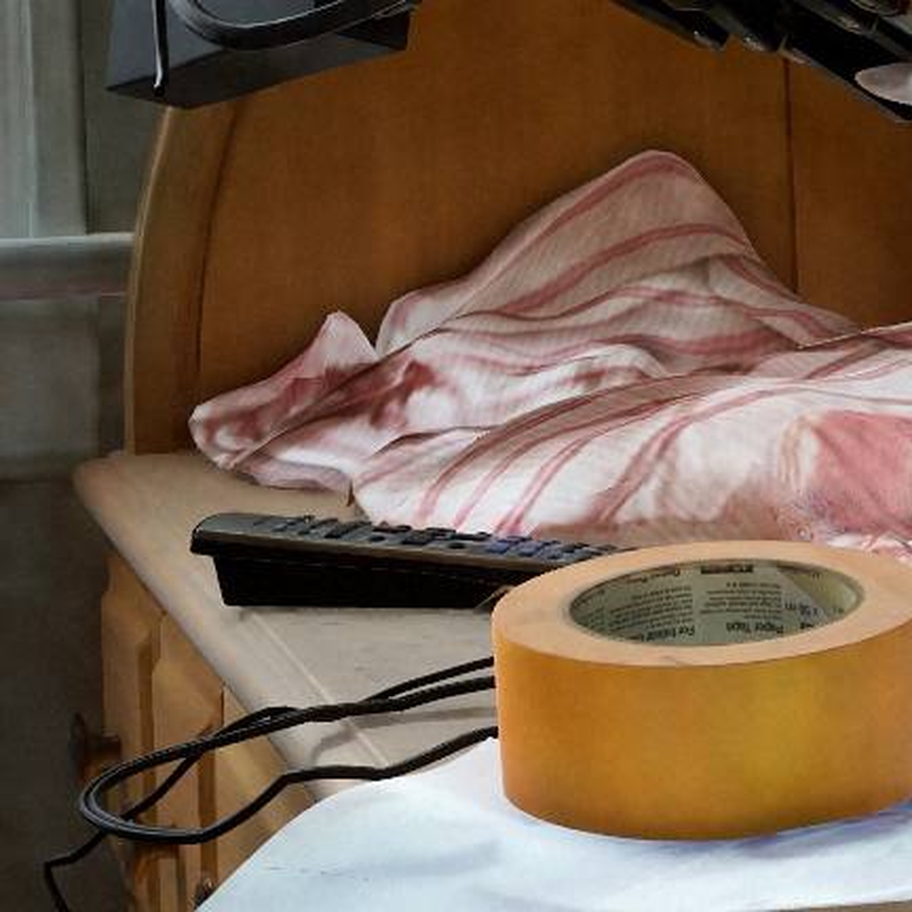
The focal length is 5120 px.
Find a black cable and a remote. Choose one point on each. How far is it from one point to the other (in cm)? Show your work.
Black cable: pixel (87, 801), depth ≈ 145.9 cm
Remote: pixel (250, 545), depth ≈ 171.0 cm
Offset across the image ≈ 7.1 cm
Depth offset = 171.0 - 145.9 = 25.1 cm
Distance = √(offset across the image² + depth offset²) = √(7.1² + 25.1²) = 26.1 cm
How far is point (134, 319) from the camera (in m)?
2.091
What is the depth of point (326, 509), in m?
1.934
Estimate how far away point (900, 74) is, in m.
1.237
